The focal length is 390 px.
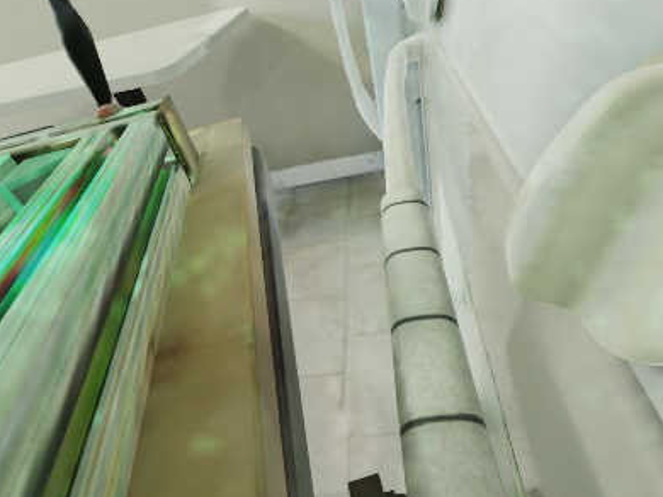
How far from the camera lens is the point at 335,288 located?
133.0 centimetres

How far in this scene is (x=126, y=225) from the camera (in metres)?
0.15

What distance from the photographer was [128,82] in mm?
847

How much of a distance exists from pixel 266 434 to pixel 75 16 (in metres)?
0.25

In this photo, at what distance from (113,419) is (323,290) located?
1240mm

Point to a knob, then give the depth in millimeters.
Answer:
(634, 213), 60 millimeters

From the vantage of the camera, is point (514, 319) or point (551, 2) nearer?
point (551, 2)

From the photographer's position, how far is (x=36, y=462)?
0.08 metres

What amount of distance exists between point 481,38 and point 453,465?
20.4 centimetres

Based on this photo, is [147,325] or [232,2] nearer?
[147,325]

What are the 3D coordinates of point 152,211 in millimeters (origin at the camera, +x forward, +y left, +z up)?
(195, 84, 16)

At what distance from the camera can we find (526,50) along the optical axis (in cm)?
14.7

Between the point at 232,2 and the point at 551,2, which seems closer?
the point at 551,2

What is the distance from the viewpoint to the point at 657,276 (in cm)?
5.8

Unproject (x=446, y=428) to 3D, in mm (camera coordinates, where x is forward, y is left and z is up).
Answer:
(106, -32, -51)

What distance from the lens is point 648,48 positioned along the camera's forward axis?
0.08 metres

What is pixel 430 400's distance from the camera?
0.11 metres

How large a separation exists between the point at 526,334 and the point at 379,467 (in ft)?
2.64
